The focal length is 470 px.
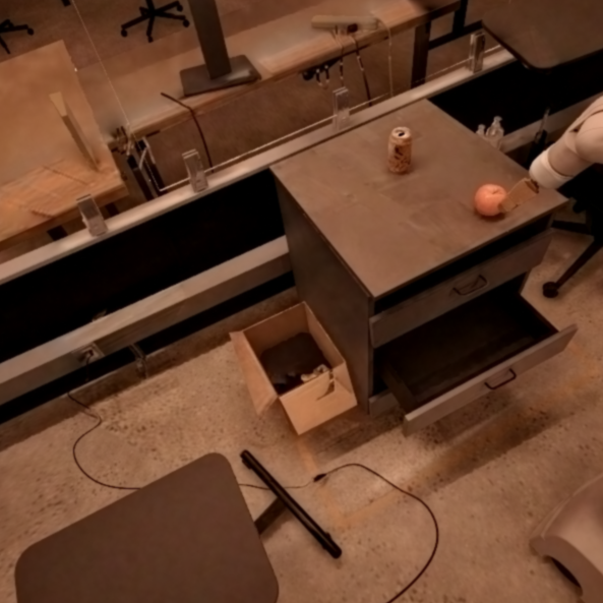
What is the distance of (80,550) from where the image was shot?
3.584 feet

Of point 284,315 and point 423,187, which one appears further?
point 284,315

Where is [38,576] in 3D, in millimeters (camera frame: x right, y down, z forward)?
(-617, 644, 1069)

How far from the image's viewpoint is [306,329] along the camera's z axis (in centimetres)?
195.8

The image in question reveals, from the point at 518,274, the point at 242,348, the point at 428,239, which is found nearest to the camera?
the point at 428,239

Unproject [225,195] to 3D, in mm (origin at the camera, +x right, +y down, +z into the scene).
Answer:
(-272, -377, 1657)

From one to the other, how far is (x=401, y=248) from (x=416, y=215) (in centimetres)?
13.1

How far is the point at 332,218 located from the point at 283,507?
1012 millimetres

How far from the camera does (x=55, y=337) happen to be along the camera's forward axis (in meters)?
1.756

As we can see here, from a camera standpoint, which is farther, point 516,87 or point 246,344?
point 516,87

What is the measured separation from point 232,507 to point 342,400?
0.669m

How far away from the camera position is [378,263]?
123.4cm

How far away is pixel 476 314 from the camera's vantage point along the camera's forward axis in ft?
5.509

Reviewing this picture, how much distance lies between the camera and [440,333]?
65.04 inches

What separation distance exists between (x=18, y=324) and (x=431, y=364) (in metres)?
1.456

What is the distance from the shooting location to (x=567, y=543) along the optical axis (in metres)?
1.354

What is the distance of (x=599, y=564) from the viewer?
129.8 cm
